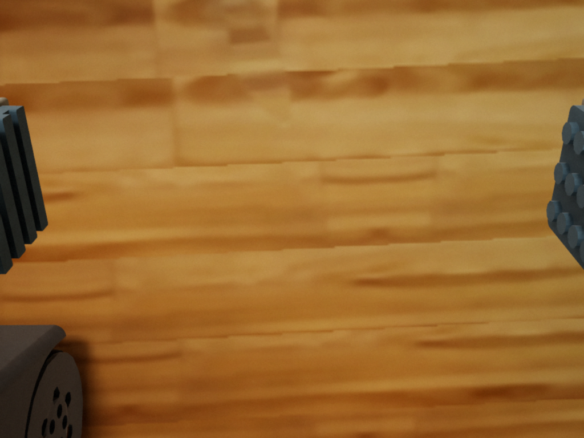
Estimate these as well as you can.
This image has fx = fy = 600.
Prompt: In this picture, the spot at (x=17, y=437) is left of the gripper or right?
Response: That's left.

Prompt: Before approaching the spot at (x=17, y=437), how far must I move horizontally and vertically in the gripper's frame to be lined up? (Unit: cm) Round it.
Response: You'd move 21 cm to the left and 31 cm down.

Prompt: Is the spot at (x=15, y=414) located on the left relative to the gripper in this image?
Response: yes

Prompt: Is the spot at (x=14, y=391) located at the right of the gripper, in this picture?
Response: no

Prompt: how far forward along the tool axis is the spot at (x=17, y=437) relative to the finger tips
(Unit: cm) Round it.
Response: That'd be 23 cm.

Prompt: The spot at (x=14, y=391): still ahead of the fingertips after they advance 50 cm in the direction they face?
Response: no

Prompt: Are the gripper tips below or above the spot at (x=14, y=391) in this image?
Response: In the image, the gripper tips are above the spot at (x=14, y=391).

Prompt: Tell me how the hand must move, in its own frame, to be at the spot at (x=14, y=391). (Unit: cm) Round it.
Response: The hand-frame displacement from the fingertips to the spot at (x=14, y=391) is 21 cm to the left, 28 cm down and 24 cm forward.

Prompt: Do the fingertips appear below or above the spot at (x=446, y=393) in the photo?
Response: In the photo, the fingertips are above the spot at (x=446, y=393).

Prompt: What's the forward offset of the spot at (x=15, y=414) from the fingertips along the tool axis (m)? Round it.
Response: Something like 0.23 m.

